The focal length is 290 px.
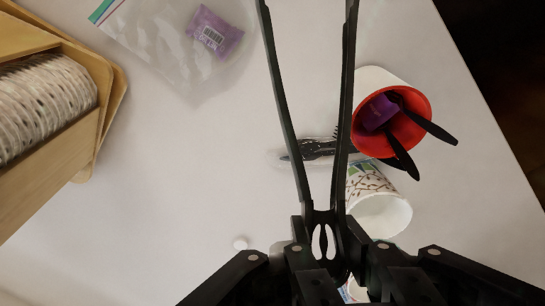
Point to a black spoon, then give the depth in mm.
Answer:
(399,151), 329 mm

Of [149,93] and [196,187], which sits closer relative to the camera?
[149,93]

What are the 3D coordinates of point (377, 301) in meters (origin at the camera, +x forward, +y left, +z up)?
(0.119, -0.044, -0.062)

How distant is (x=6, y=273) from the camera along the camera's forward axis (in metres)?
0.634

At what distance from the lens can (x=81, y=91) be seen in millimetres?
347

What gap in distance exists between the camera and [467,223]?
1.759ft

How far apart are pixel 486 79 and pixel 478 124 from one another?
77.3 centimetres

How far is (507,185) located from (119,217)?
27.49 inches

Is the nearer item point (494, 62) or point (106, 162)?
point (106, 162)

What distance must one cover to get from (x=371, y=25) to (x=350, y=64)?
23.2cm

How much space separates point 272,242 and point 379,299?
468 mm

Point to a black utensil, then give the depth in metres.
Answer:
[449, 139], 0.284 metres

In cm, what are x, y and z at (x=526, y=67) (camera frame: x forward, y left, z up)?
(93.2, -82.9, 27.9)

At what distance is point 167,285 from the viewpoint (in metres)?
0.649

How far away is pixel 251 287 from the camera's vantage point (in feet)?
0.360

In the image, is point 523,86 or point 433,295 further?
point 523,86

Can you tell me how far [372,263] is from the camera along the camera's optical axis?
120 mm

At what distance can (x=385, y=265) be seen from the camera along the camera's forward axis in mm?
106

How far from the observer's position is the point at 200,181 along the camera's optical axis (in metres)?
0.494
